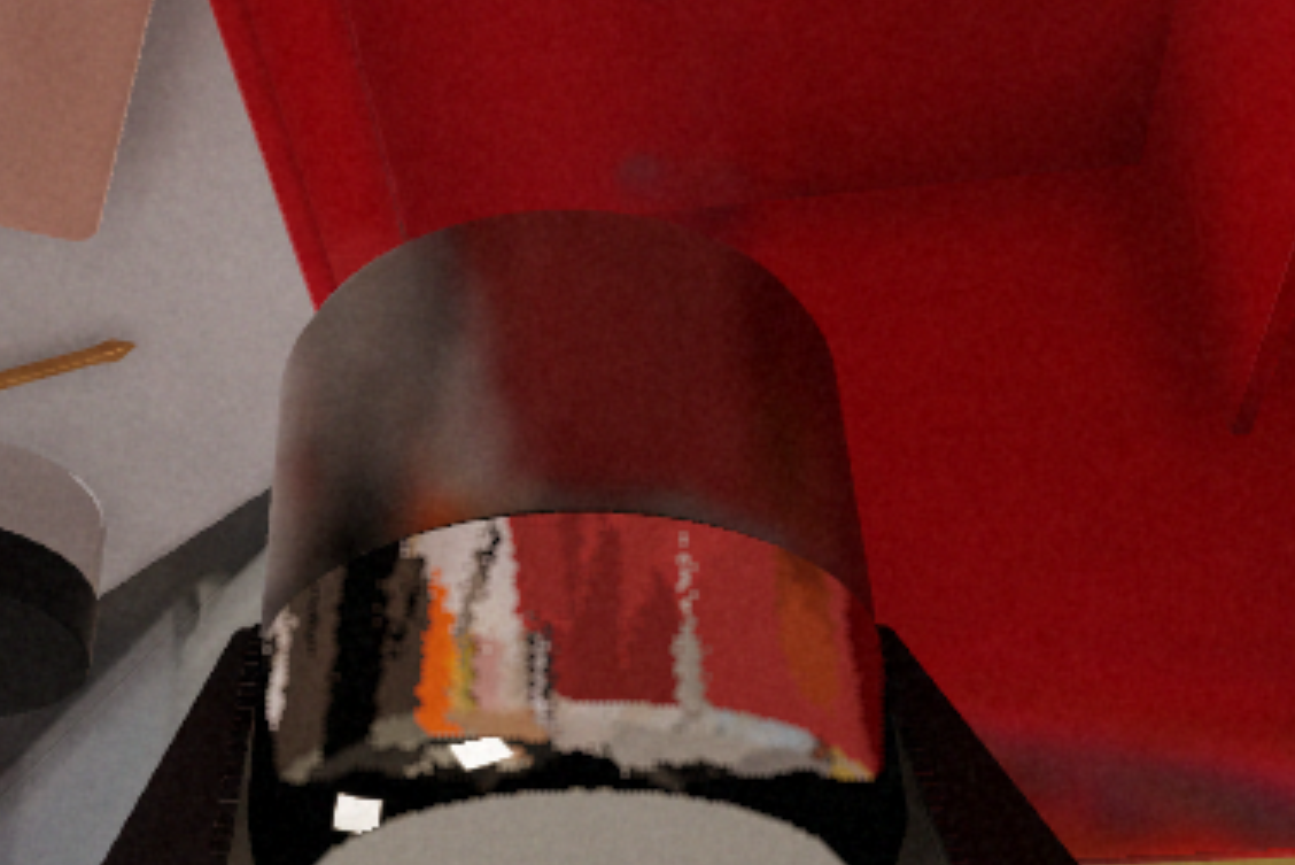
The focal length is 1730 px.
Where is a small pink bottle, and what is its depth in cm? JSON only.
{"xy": [46, 77], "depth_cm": 35.4}
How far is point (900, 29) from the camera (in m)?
0.185
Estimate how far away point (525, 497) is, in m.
0.097
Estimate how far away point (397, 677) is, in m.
0.093
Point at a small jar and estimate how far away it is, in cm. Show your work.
Position in the image: (521, 315)
Edges: (275, 428), (843, 412)
Apparent span = sqrt((843 - 275)**2 + (428 - 412)**2) = 568 px
Actual span ~ 3.7 cm
Depth = focal length * actual span / apparent span = 1730 * 3.7 / 568 = 11.3 cm
